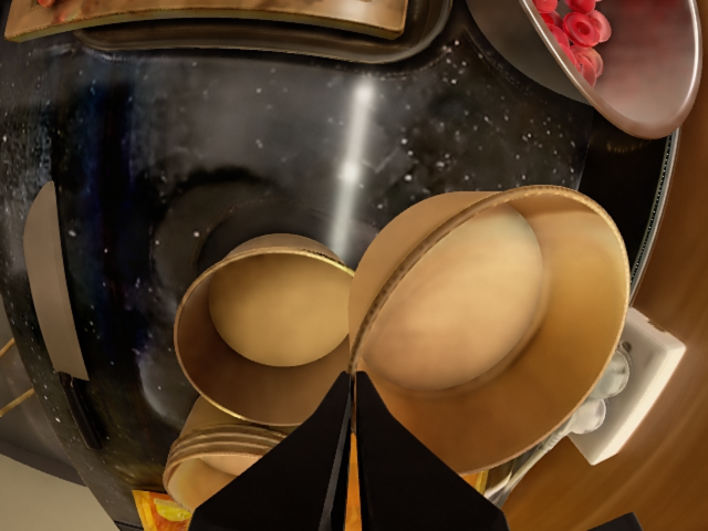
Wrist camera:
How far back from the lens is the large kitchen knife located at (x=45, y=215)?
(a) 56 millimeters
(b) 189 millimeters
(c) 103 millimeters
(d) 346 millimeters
b
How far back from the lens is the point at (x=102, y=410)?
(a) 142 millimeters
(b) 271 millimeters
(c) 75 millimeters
b
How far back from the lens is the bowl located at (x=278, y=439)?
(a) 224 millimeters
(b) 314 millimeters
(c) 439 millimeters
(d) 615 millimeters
a
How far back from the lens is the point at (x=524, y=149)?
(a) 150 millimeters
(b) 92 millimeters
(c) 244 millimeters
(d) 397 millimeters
c
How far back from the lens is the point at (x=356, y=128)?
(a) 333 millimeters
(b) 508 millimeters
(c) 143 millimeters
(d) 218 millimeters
d
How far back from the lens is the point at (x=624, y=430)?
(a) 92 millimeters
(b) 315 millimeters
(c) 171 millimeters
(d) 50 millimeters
c
